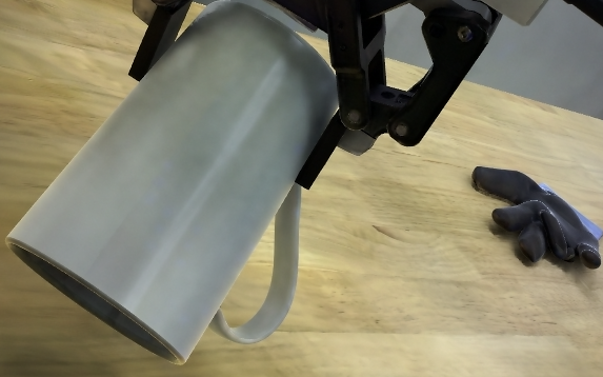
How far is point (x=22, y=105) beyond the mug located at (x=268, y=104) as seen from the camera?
Roughly 0.199 metres.

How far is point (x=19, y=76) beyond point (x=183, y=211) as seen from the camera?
Roughly 0.244 metres.

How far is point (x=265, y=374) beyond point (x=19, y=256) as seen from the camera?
Roughly 0.096 metres.

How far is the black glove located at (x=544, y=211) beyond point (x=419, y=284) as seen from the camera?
Roughly 0.172 metres.

